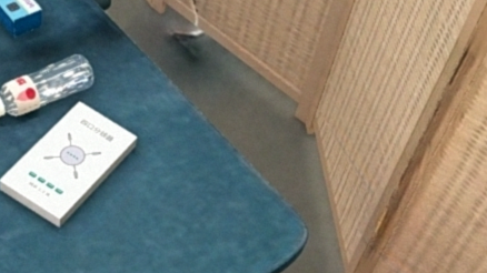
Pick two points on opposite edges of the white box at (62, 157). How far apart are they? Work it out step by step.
Actual span ~ 11.4 cm
Edges: (42, 138), (95, 188)
Apparent span = sqrt((95 - 42)**2 + (188 - 138)**2) = 73 px
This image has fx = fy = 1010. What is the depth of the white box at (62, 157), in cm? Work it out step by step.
Depth = focal length * actual span / apparent span = 1010 * 11.4 / 73 = 157.7 cm
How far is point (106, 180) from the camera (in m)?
1.529
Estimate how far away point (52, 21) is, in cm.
170.9
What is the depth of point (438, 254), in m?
2.038
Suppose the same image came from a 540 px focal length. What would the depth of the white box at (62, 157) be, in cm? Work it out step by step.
Depth = focal length * actual span / apparent span = 540 * 11.4 / 73 = 84.3 cm
